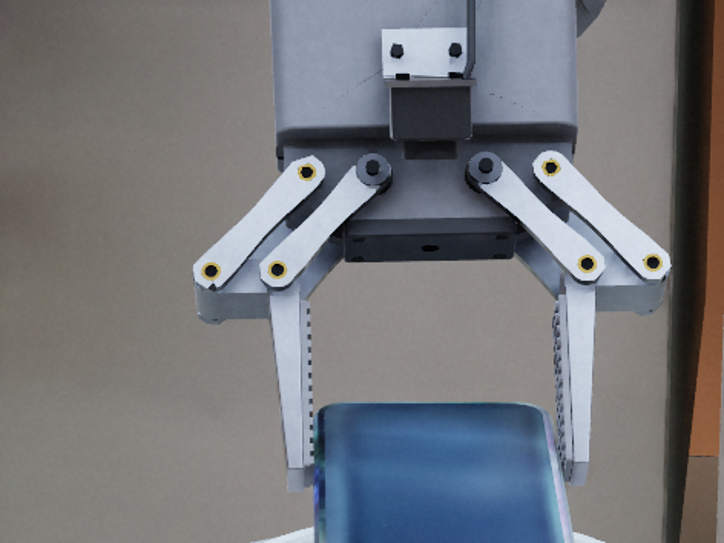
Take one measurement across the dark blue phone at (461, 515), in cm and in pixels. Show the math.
Real span ≈ 7.6 cm
Endpoints: (312, 515), (570, 515)
Span in the image = 570 - 312 = 258 px
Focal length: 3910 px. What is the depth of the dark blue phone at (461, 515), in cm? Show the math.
Distance from the camera = focal length × real span / span in the image = 3910 × 7.6 / 258 = 115.2 cm
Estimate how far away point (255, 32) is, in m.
2.44
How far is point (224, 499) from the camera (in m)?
2.57
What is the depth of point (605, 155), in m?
2.45
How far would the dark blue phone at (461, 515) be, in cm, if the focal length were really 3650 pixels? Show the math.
Distance from the camera = focal length × real span / span in the image = 3650 × 7.6 / 258 = 107.5 cm
